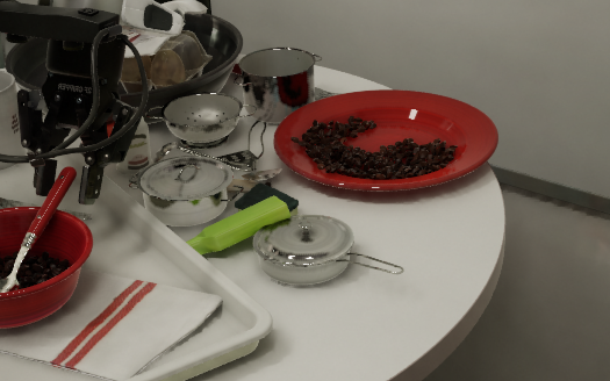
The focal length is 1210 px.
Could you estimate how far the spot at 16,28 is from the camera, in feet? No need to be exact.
approx. 4 ft
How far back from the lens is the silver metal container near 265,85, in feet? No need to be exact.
approx. 5 ft
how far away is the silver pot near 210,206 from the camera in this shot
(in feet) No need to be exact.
approx. 4 ft
